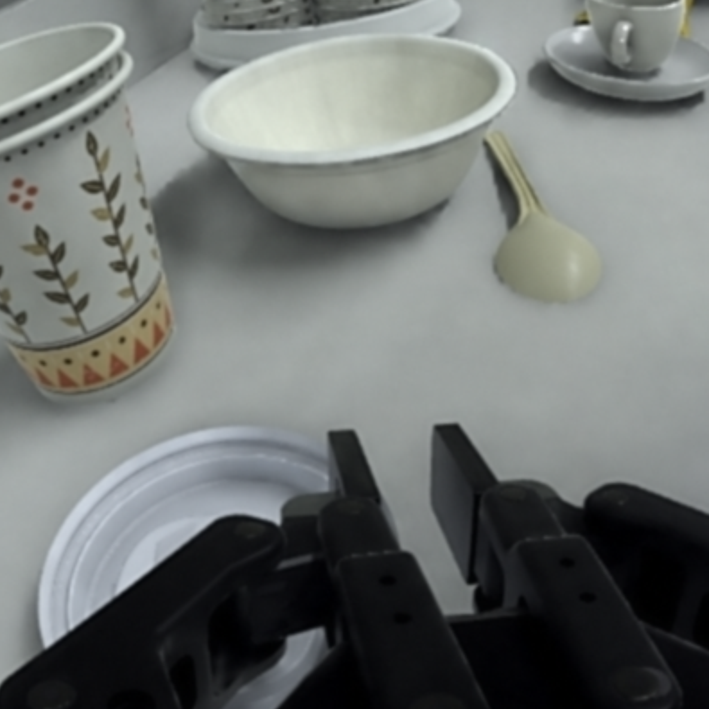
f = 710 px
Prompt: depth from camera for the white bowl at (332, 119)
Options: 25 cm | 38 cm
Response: 38 cm

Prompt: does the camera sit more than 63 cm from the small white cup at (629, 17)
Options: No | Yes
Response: No

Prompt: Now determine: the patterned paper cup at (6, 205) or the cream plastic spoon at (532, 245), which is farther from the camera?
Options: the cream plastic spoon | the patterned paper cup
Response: the cream plastic spoon

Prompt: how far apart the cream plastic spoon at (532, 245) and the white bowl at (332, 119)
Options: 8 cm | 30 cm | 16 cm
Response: 16 cm

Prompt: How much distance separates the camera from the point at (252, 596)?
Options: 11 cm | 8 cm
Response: 11 cm

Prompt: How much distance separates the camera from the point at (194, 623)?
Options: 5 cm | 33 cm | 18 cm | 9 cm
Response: 9 cm

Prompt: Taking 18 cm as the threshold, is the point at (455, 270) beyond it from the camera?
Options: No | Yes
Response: Yes

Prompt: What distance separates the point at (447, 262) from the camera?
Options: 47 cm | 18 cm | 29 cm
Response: 29 cm

